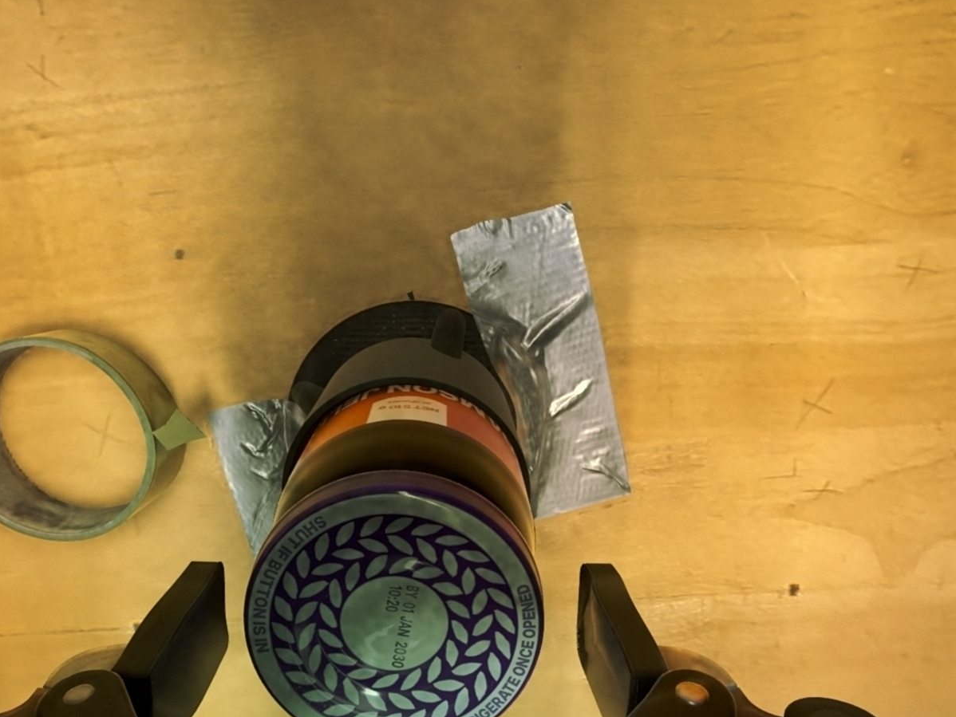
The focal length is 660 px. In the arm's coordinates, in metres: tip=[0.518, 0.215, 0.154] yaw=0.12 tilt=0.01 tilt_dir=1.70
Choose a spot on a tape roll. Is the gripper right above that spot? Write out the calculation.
Tape roll: pixel (162, 419)
Going straight down, the gripper lands at: (420, 431)
Gap right in the picture: about -0.100 m
Gap up in the picture: about 0.008 m
Picture right, in the arm's axes = (cos(yaw), sin(yaw)) = (cos(0.12), sin(0.12)) = (0.993, 0.120)
Picture up, in the arm's axes = (-sin(yaw), cos(yaw)) = (-0.120, 0.993)
Move = gap right * picture right + gap up * picture up = -0.100 * (0.993, 0.120) + 0.008 * (-0.120, 0.993) = (-0.100, -0.004) m
Goal = tip + move = (0.518, 0.215) + (-0.100, -0.004) = (0.418, 0.211) m
Distance to move = sqrt((-0.100)^2 + (-0.004)^2) = 0.100 m
Lined up (within 0.02 m)? 0.100 >= 0.02, so no
